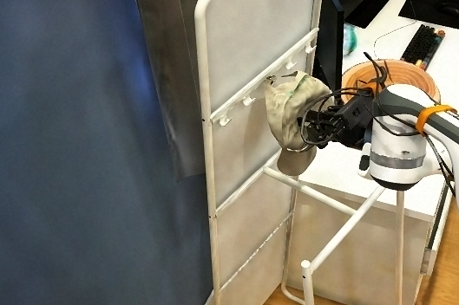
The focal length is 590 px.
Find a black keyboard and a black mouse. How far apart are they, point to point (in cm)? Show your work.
Black keyboard: pixel (419, 50), depth ~ 221.1 cm
Black mouse: pixel (449, 7), depth ~ 240.4 cm
Difference in the image plane ~ 27.1 cm
Depth difference = 240.4 - 221.1 = 19.3 cm
Total distance = sqrt(difference in the image plane**2 + depth difference**2) = sqrt(27.1**2 + 19.3**2) = 33.3 cm
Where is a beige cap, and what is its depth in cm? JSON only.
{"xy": [308, 87], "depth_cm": 126.5}
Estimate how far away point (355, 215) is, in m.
1.367
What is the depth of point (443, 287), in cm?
235.7
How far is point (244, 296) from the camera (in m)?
1.987
